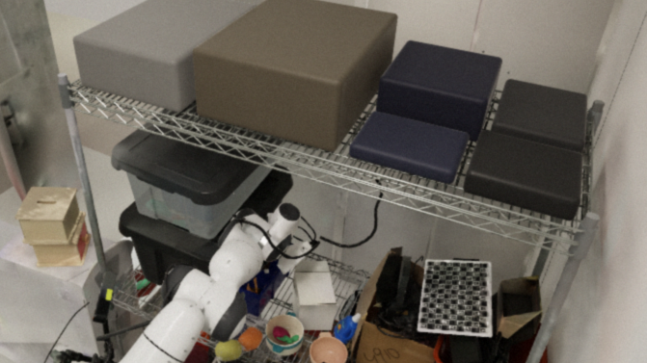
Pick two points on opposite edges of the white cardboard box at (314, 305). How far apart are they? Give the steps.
Real size: about 22.9 cm
Edges: (314, 261), (314, 330)
Apparent size = 330 - 261 = 69 px
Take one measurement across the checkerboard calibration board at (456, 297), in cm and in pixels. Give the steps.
Real size: about 19.6 cm
Edges: (421, 296), (491, 299)
Apparent size = sqrt((491 - 421)^2 + (299 - 296)^2) = 70 px
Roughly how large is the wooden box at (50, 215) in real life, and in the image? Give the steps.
Real size: about 23.9 cm
Edges: (14, 215), (81, 215)
Apparent size = 81 - 14 = 67 px
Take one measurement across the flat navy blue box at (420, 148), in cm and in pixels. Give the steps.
Real size: about 23.7 cm
Edges: (358, 131), (461, 159)
Apparent size = sqrt((461 - 358)^2 + (159 - 131)^2) = 107 px
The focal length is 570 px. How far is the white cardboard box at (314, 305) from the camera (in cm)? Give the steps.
Depth = focal length * real size / apparent size = 570 * 22.9 / 69 = 189.2 cm
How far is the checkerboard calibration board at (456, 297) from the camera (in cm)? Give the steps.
Depth = focal length * real size / apparent size = 570 * 19.6 / 70 = 159.6 cm
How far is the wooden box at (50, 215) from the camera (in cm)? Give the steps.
Depth = focal length * real size / apparent size = 570 * 23.9 / 67 = 203.3 cm
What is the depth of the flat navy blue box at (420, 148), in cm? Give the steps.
Depth = focal length * real size / apparent size = 570 * 23.7 / 107 = 126.3 cm
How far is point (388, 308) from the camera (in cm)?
176.3
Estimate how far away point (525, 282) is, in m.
1.687
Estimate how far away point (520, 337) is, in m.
1.600
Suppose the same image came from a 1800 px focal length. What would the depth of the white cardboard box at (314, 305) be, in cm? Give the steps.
Depth = focal length * real size / apparent size = 1800 * 22.9 / 69 = 597.4 cm
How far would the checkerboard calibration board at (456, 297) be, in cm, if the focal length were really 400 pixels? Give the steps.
Depth = focal length * real size / apparent size = 400 * 19.6 / 70 = 112.0 cm
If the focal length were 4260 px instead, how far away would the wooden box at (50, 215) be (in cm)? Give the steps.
Depth = focal length * real size / apparent size = 4260 * 23.9 / 67 = 1519.6 cm
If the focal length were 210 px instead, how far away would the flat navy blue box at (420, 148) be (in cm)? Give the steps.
Depth = focal length * real size / apparent size = 210 * 23.7 / 107 = 46.5 cm
